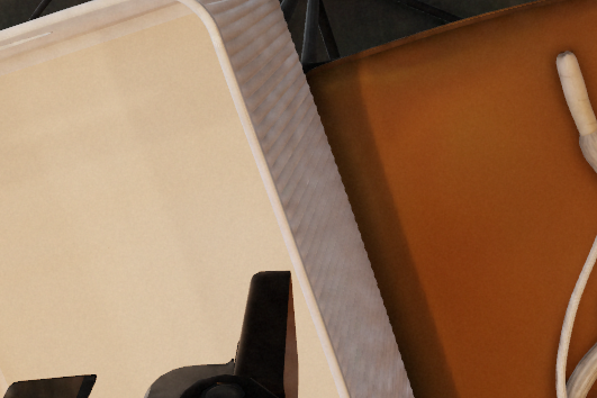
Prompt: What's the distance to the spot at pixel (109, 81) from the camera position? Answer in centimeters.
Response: 54.5 cm

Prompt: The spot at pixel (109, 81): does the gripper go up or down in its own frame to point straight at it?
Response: down

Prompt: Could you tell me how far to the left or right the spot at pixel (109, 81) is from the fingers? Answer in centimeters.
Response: 17.4 cm to the left

